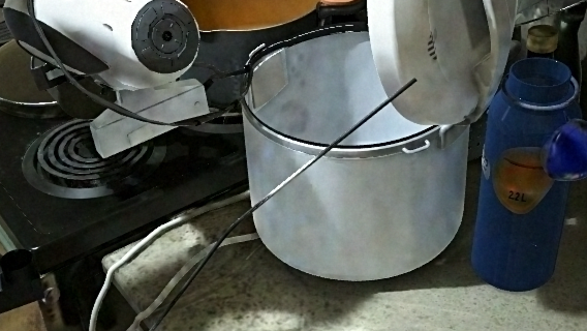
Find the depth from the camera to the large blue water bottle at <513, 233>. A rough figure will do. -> 109 cm.
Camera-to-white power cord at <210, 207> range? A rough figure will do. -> Maybe 130 cm.
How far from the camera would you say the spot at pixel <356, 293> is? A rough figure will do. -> 117 cm from the camera.
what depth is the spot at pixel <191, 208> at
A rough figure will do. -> I'd estimate 129 cm.
